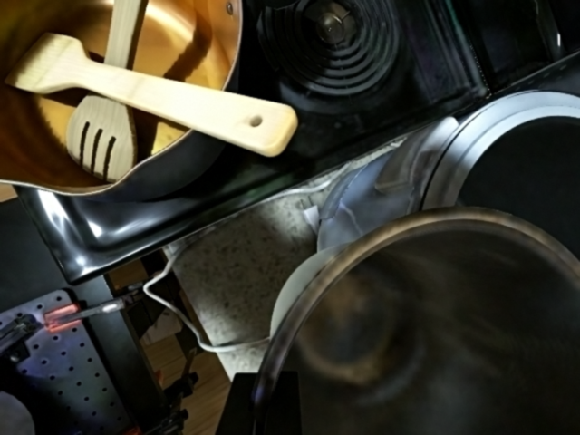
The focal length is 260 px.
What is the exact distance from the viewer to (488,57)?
36.0 cm

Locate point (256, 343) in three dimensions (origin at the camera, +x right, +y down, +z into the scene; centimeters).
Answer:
(-3.9, 14.6, 30.1)

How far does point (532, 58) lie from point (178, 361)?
1.358 m

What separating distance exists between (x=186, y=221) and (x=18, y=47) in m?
0.221

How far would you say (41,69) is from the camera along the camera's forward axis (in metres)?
0.223

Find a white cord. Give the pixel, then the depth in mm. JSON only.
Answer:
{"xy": [193, 328], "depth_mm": 391}

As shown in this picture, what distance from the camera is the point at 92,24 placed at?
262 mm

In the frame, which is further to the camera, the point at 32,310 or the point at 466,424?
the point at 32,310

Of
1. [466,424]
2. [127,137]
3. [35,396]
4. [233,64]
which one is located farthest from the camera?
[35,396]

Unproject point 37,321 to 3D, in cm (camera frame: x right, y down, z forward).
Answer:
(-36.0, 14.8, 37.2)

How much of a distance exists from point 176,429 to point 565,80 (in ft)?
2.141

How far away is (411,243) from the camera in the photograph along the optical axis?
101 mm

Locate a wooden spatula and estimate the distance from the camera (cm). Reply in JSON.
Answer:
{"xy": [246, 130], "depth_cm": 13.1}

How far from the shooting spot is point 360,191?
258mm

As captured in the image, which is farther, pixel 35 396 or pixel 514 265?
pixel 35 396

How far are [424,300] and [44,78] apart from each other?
1.060 feet

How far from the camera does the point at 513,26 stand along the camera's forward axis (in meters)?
0.324

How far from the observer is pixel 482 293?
100mm

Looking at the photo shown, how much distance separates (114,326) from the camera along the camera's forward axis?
40.5 centimetres
